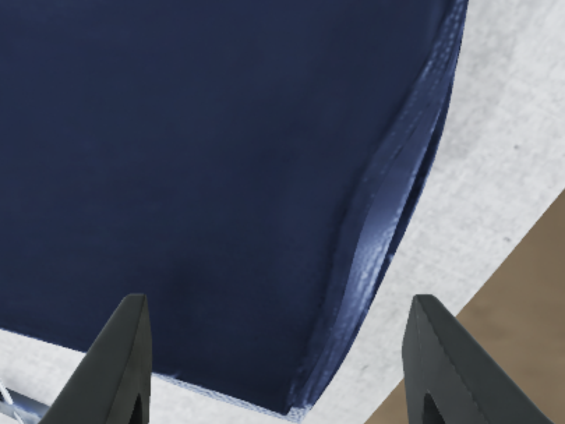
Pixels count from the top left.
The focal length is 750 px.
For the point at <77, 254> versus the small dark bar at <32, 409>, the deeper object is the small dark bar at <32, 409>.
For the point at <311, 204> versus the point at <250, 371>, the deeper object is the point at <250, 371>.
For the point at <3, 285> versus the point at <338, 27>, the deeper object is the point at <3, 285>.
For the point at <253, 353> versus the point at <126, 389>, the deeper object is the point at <253, 353>.
